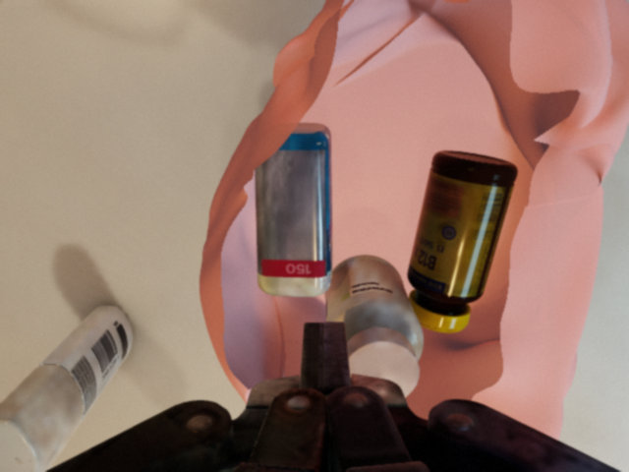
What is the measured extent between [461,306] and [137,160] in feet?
0.744

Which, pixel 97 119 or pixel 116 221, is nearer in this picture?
pixel 97 119

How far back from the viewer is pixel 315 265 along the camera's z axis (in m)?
0.242

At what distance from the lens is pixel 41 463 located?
222 mm

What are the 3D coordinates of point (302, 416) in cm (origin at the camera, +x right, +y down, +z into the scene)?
(-0.2, 3.3, 8.2)

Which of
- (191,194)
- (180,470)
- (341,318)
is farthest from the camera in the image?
(191,194)

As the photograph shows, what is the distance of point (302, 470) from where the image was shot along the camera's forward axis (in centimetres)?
6.3

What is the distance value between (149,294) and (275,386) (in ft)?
0.806

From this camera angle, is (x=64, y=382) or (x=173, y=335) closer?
(x=64, y=382)

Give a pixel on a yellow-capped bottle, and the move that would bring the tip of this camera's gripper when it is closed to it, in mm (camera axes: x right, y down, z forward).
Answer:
[447,252], offset (74, -26, 122)

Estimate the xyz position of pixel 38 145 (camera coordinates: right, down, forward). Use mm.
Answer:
(-178, -59, 285)

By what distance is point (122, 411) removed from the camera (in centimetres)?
35.4

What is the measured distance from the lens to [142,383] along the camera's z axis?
0.345 meters

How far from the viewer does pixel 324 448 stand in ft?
0.251

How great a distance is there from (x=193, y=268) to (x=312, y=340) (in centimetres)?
21.3

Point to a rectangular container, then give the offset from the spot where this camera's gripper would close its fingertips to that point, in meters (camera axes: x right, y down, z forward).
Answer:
[300, 196], offset (-0.010, -0.056, 0.098)

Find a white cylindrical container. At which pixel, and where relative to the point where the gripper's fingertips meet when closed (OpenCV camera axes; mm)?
[101, 350], offset (-141, 39, 155)

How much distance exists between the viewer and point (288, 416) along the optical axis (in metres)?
0.082

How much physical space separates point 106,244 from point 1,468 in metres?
0.141

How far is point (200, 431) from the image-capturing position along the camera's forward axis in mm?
78
